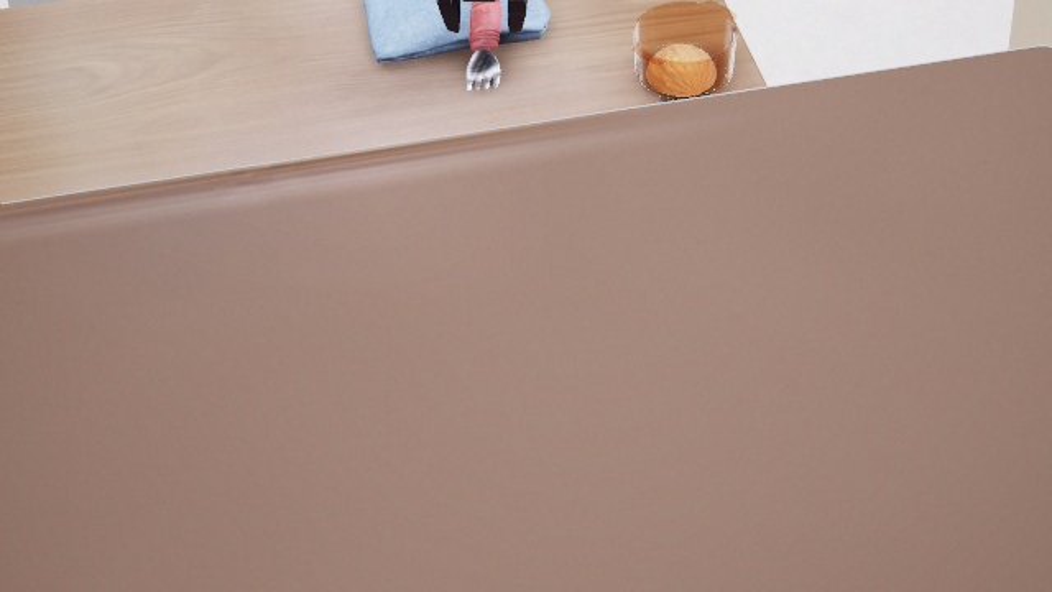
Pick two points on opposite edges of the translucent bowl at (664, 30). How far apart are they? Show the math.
Physical span: about 8.0 cm
Edges: (634, 52), (734, 48)
Apparent span = sqrt((734 - 634)^2 + (52 - 48)^2) = 100 px
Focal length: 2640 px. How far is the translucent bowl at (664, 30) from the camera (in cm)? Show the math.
Distance from the camera = focal length * physical span / apparent span = 2640 * 8.0 / 100 = 211.2 cm
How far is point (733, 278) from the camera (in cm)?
180.0
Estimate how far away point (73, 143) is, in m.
2.097
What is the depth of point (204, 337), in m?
1.766
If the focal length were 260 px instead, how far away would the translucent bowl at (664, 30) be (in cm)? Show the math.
Distance from the camera = focal length * physical span / apparent span = 260 * 8.0 / 100 = 20.8 cm
